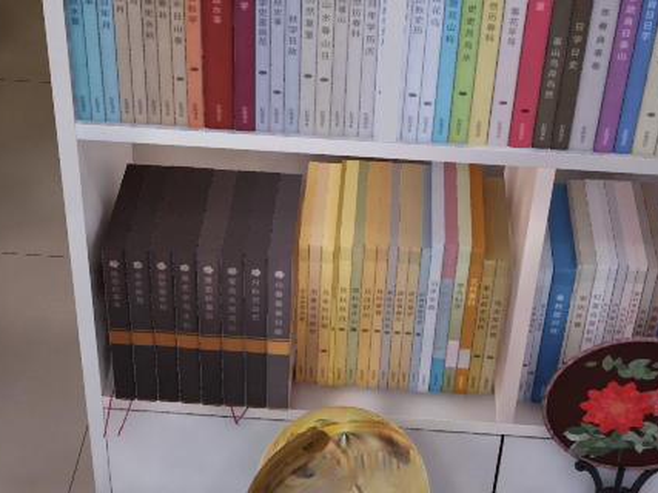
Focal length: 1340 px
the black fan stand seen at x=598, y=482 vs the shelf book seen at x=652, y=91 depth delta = 0.30 meters
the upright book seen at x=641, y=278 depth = 1.52 meters
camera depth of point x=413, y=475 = 1.49 meters
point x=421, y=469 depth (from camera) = 1.52 meters
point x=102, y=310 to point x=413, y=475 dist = 0.42 meters
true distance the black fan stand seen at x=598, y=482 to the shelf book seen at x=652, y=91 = 0.53 meters
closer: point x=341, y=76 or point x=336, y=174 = Point x=341, y=76
